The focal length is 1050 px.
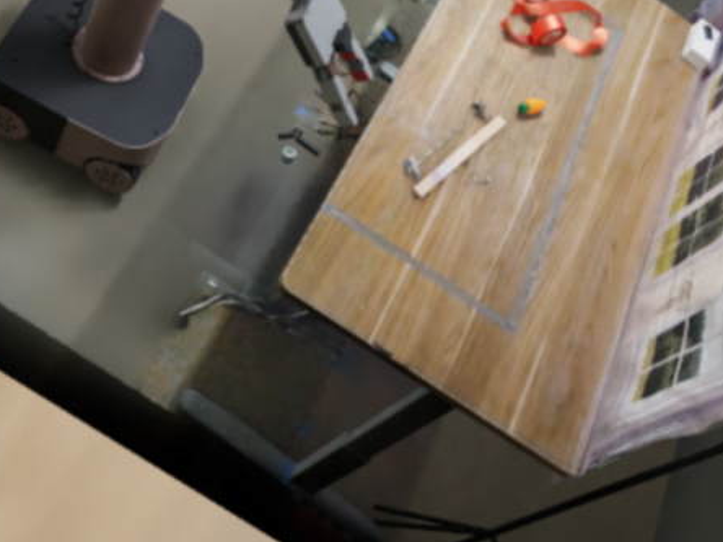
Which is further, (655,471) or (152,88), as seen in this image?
(152,88)

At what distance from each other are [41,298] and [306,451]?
824mm

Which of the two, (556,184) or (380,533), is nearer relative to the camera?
(556,184)

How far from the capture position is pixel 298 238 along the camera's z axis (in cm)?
316.1

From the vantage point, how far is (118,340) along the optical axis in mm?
2783

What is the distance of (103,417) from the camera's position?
2.684 meters

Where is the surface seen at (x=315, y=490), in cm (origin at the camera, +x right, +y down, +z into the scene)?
(-12.2, 57.7, 277.3)

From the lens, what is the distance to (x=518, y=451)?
319.4 centimetres

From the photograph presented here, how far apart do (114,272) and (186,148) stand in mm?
477

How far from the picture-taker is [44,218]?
111.46 inches

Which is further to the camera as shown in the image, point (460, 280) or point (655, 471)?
point (460, 280)

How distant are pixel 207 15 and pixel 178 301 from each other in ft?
3.344

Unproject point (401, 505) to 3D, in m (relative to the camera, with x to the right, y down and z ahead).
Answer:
(0.111, 0.654, 2.951)

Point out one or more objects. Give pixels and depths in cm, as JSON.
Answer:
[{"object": "white box", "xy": [704, 34], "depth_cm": 289.9}, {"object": "red orange ribbon", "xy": [556, 33], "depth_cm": 261.1}, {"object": "wooden hanger", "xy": [446, 168], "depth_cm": 233.6}]

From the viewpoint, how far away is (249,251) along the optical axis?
10.069ft

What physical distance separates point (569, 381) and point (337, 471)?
676mm

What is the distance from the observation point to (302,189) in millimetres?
3239

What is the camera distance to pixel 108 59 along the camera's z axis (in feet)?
8.930
